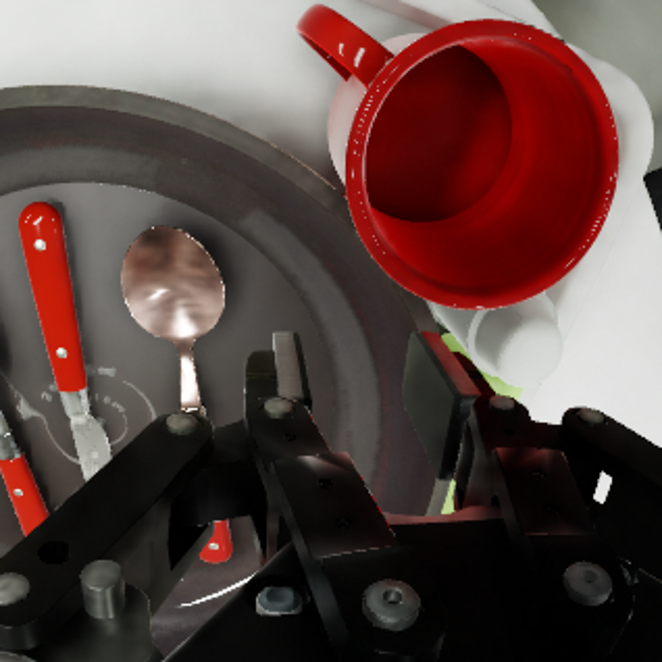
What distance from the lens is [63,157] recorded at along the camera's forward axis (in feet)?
0.770

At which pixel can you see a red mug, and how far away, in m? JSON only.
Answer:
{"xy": [502, 219], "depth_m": 0.249}

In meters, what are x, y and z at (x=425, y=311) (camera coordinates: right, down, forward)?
(0.034, -0.007, 0.229)

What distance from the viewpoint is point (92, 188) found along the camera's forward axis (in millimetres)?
246

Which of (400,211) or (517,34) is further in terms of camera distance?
(400,211)

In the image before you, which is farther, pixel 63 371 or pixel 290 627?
pixel 63 371

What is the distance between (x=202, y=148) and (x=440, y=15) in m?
0.101

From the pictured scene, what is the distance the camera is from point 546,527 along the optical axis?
0.087 meters

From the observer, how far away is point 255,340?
285mm

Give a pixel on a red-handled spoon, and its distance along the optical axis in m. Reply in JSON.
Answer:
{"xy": [184, 273], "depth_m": 0.258}

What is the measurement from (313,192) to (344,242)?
0.037 m

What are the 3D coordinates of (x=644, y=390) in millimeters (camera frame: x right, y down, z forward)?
(179, 34, 341)

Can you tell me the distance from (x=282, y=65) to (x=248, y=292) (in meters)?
0.096

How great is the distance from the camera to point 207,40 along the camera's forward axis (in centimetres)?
23.1

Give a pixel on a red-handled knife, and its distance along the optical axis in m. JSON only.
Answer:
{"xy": [36, 242], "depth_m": 0.240}

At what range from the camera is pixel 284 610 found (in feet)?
0.258

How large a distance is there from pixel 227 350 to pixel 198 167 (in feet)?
0.277

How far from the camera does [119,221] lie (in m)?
0.254

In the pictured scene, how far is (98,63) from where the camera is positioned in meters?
0.228

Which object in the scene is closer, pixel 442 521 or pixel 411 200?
pixel 442 521
